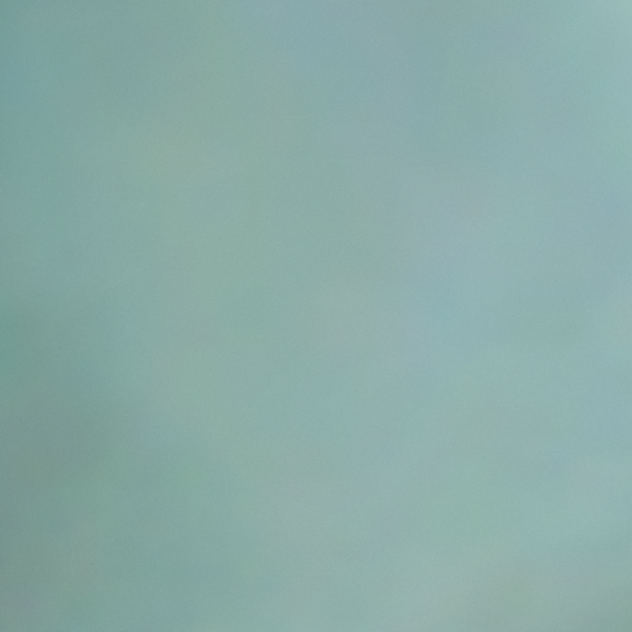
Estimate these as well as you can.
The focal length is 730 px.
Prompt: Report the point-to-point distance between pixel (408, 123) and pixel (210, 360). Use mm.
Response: Around 16 mm

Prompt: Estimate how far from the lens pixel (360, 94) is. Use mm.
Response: Around 34 mm

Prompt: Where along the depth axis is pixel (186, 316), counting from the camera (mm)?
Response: Around 38 mm

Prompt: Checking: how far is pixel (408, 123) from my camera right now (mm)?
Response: Around 35 mm

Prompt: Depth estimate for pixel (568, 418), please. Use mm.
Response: Around 40 mm

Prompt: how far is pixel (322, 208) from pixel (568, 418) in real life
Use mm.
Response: Around 18 mm

